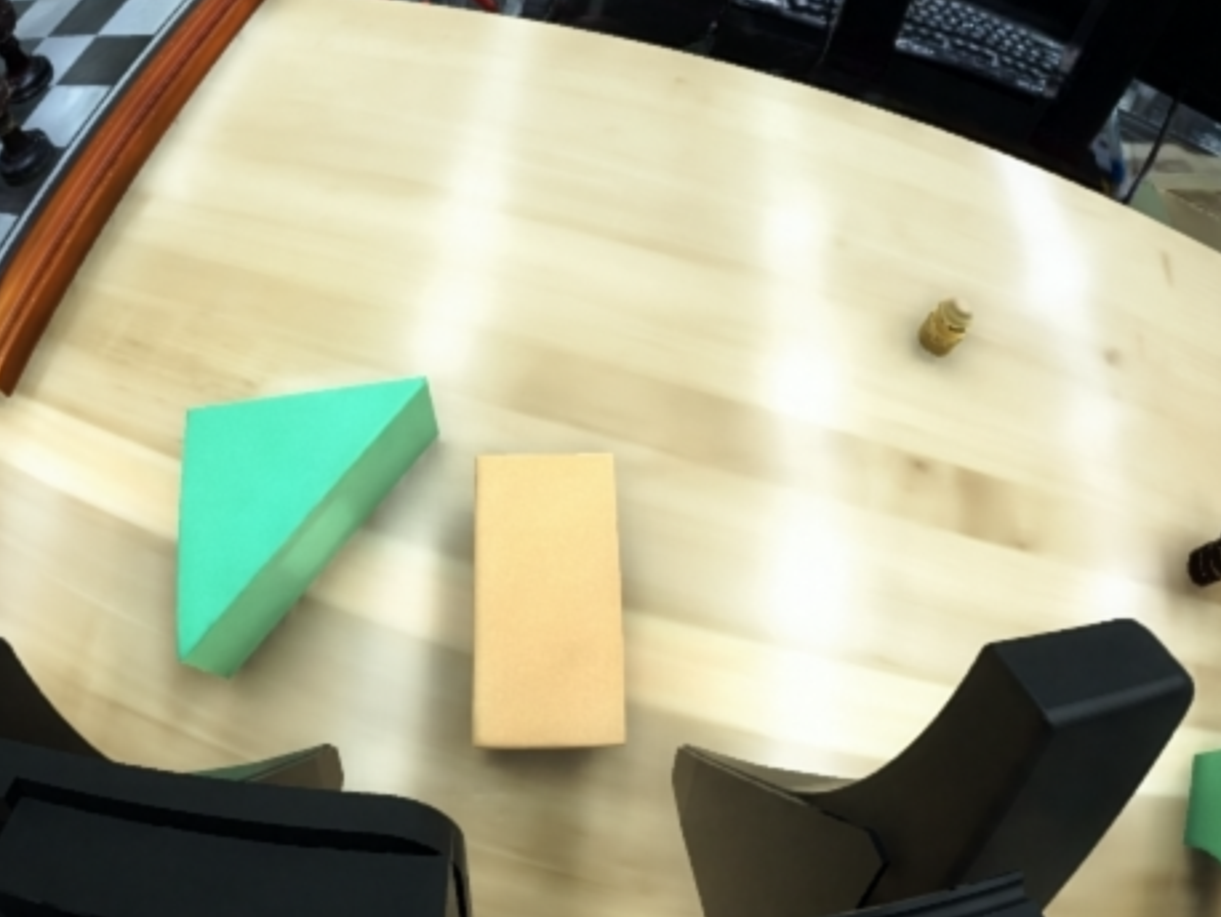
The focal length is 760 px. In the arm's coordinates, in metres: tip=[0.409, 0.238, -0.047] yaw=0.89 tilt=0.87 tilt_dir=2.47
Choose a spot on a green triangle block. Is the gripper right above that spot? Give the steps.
Green triangle block: pixel (275, 505)
Spot straight below the gripper: (511, 763)
Gap right in the image ≈ -0.062 m
Gap up in the image ≈ 0.066 m
Image right, in the arm's axes = (cos(yaw), sin(yaw)) = (cos(0.89), sin(0.89)) = (0.629, 0.777)
Image up, in the arm's axes = (-sin(yaw), cos(yaw)) = (-0.777, 0.629)
Move = gap right × image right + gap up × image up = -0.062 × (0.629, 0.777) + 0.066 × (-0.777, 0.629) = (-0.090, -0.007) m
New position = tip + move = (0.409, 0.238) + (-0.090, -0.007) = (0.319, 0.231) m
Distance to move = √((-0.090)² + (-0.007)²) = 0.090 m
Lined up (within 0.02 m)? 0.090 ≥ 0.02, so no
